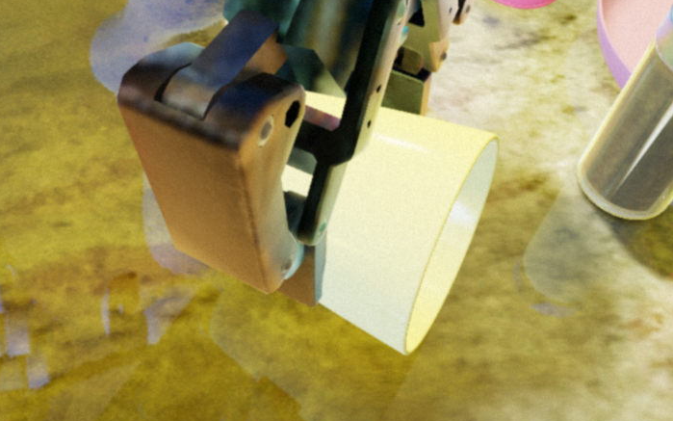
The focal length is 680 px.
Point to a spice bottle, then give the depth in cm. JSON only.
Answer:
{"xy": [670, 150], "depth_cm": 26.8}

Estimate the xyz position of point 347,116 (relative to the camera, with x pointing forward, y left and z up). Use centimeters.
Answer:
(15.7, -0.2, 2.2)

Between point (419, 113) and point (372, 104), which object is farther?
point (419, 113)

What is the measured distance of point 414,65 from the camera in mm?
221

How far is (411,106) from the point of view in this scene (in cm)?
23.3

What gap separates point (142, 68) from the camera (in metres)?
0.122

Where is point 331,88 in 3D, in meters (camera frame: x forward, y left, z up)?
(0.158, 0.001, 0.028)

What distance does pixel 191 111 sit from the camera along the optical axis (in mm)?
119

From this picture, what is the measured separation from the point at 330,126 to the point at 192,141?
0.050 m

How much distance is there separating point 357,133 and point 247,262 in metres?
0.039

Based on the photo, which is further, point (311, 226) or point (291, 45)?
point (311, 226)

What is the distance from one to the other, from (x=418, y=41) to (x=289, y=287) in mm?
84

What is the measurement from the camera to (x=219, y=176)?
124mm

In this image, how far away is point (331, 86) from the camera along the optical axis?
15.6 centimetres

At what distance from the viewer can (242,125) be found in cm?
11.5

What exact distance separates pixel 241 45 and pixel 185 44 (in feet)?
0.042

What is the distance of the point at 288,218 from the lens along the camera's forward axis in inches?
6.58

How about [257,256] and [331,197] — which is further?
[331,197]
